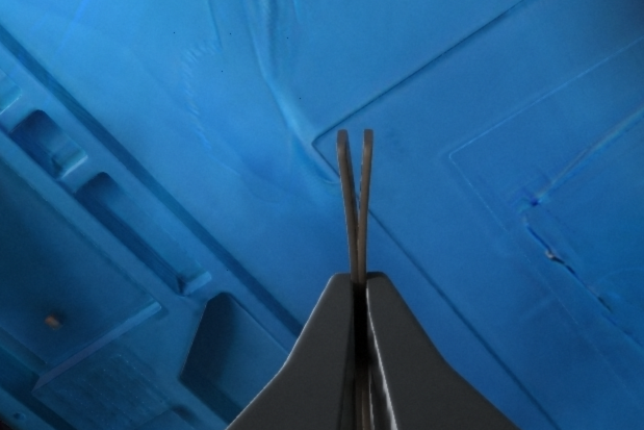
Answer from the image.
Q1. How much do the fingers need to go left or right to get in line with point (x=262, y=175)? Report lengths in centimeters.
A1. 2.1 cm left

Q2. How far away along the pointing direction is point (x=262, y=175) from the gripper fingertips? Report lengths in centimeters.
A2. 4.9 cm

